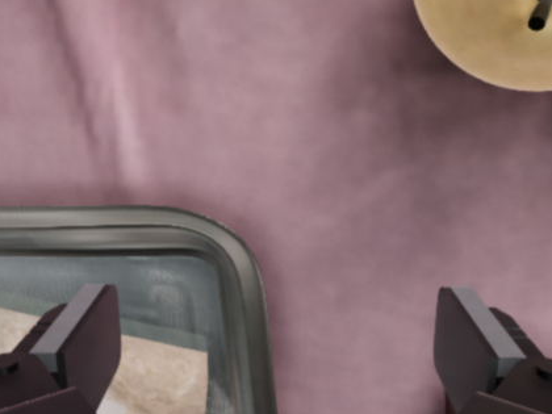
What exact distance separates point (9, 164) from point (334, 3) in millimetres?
158

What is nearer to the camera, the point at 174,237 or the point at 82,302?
the point at 82,302

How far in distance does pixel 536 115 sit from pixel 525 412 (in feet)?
0.532

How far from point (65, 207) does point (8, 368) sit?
159 mm

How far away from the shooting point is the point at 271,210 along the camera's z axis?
254 mm

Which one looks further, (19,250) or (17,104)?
(19,250)

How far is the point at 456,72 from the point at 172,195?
0.404ft

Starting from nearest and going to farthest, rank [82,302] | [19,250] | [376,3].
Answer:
[82,302] → [376,3] → [19,250]

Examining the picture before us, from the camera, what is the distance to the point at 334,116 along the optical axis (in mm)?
237

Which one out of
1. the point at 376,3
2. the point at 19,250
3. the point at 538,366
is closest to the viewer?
the point at 538,366

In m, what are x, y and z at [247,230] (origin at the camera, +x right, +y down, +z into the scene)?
(-0.012, 0.010, 0.260)

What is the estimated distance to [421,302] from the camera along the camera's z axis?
0.255 meters

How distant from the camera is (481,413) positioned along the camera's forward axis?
84 mm

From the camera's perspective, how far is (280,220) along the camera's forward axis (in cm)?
25.5

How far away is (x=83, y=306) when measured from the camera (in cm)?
13.2

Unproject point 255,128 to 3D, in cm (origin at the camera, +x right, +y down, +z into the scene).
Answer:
(-0.8, -3.1, 24.4)

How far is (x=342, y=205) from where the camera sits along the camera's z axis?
247 millimetres

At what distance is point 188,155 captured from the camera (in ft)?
0.834

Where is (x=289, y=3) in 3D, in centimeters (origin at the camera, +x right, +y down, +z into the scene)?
(0.5, -7.4, 22.7)

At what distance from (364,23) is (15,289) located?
7.90 inches

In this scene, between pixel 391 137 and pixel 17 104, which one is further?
pixel 17 104

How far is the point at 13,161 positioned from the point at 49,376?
7.58 inches

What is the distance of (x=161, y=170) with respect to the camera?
25.9 cm
